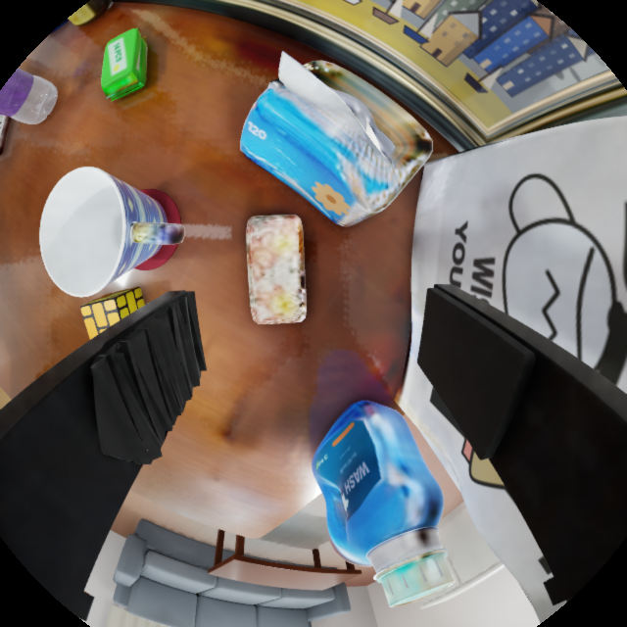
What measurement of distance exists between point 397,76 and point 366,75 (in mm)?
33

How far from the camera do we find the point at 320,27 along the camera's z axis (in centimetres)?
15.7

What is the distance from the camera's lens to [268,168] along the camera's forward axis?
221 millimetres

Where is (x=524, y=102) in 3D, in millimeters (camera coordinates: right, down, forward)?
(198, -198, 133)

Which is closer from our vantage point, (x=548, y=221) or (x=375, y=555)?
(x=548, y=221)

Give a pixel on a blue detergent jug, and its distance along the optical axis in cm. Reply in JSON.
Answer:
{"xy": [391, 511], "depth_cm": 17.2}

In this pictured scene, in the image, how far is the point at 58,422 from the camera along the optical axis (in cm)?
2.4

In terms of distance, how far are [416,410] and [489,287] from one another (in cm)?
17.2

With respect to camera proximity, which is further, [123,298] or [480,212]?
[123,298]

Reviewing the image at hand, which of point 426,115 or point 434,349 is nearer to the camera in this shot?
point 434,349

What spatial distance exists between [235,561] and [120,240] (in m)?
1.743

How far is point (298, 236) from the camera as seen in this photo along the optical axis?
0.234m

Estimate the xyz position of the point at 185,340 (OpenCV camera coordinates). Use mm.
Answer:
(-37, 8, 70)

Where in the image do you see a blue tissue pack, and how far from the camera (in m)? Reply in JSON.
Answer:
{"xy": [282, 135], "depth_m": 0.163}

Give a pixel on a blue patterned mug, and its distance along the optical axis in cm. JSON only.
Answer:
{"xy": [84, 218], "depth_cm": 16.7}

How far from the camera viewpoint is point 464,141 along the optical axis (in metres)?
0.216

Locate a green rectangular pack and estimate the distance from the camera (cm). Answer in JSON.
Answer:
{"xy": [131, 74], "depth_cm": 14.8}

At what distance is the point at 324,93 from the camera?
0.132 meters

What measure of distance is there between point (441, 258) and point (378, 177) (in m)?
0.100

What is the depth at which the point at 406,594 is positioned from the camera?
0.108 m

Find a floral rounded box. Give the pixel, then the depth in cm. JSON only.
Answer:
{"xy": [273, 298], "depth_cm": 24.9}

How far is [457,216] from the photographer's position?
196mm
